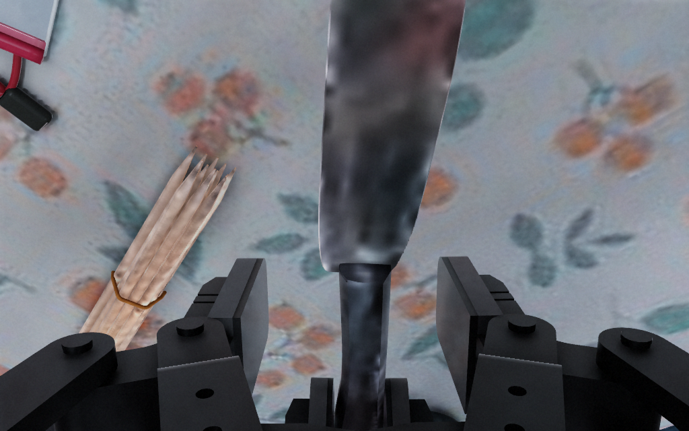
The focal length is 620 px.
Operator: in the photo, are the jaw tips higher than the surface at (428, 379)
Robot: yes
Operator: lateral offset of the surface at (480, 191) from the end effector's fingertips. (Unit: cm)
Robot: right 6.0 centimeters
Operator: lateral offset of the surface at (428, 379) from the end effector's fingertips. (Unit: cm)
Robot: right 5.0 centimeters
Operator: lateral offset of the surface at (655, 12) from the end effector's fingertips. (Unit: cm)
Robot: right 11.2 centimeters
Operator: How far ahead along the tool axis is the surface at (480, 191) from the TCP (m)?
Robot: 0.131 meters
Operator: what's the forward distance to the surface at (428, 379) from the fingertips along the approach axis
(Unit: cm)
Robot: 19.0 centimeters
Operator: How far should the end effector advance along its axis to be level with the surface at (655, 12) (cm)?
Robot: 9.6 centimeters
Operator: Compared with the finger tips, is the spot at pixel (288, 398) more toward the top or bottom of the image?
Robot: bottom
